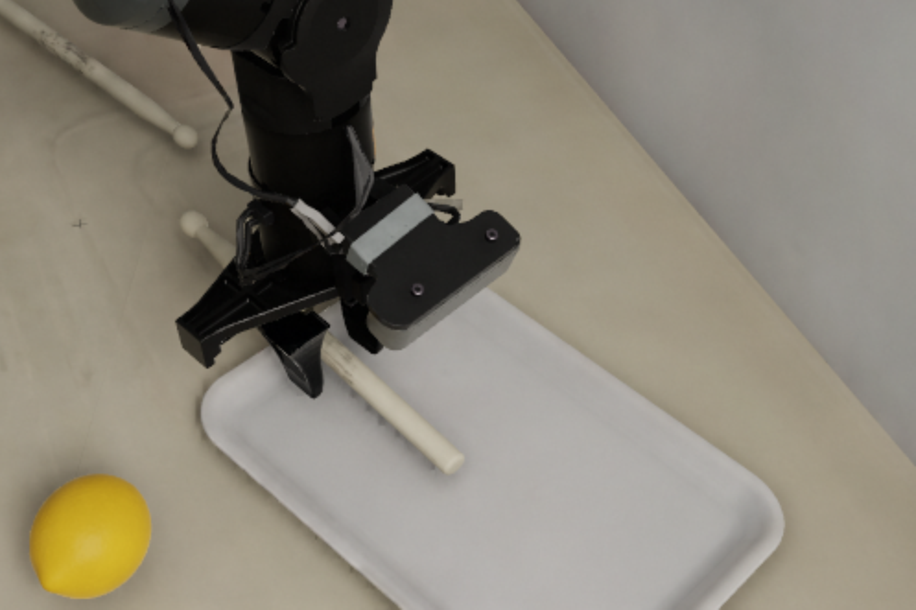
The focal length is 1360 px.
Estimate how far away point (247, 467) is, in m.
0.676
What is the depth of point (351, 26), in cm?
54.1
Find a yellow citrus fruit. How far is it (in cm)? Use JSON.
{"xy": [105, 524], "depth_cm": 59.9}
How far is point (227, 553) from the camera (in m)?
0.651
